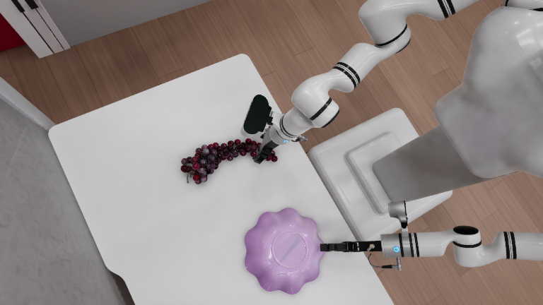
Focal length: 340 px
From the viewpoint of this photo, the spot at pixel x=228, y=22 is 6.4 feet away.
Relative to the camera, the dark red grapes seen at x=204, y=169 sits at a depth of 2.9 feet.
In camera coordinates, the spot at pixel x=175, y=156 has a depth of 3.0 feet.
